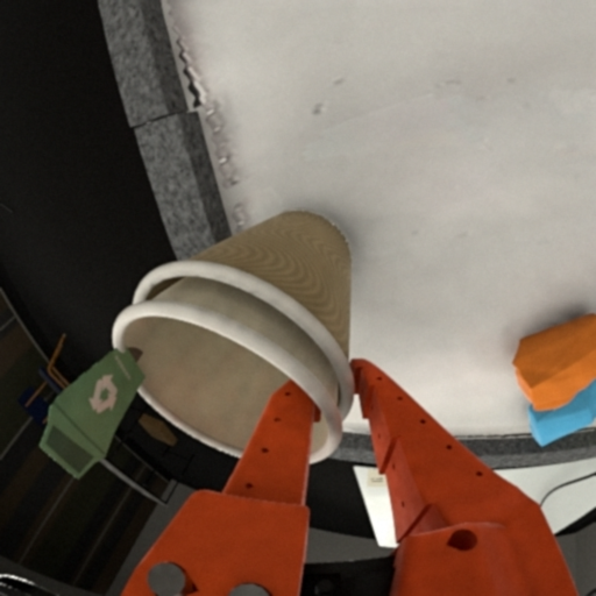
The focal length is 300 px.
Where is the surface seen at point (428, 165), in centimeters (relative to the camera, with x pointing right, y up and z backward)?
(5.9, 5.9, -11.7)

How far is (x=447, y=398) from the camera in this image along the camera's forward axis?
19.7 cm

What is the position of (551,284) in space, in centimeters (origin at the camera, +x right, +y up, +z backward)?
(13.9, 0.7, -12.4)

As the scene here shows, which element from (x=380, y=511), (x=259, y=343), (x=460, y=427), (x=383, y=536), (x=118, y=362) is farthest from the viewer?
(x=383, y=536)

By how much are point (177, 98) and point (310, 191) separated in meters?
0.087

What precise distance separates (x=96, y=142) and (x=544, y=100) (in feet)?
4.822

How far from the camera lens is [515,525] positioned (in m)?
0.030

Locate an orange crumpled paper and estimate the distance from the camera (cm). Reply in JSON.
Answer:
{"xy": [572, 348], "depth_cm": 10.9}

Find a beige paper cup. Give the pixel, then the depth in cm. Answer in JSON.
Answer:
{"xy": [306, 243], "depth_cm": 10.8}

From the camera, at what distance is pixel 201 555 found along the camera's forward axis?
0.026 meters

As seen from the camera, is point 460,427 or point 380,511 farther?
point 380,511

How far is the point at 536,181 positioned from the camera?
10.0 cm

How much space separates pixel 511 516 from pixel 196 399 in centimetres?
11.9

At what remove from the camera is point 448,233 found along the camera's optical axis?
132mm

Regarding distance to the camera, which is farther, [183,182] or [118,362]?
[183,182]

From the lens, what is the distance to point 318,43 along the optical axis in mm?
98

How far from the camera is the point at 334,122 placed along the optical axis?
12.0 cm

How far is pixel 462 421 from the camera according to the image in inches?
8.18

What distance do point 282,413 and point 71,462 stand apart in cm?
6.8
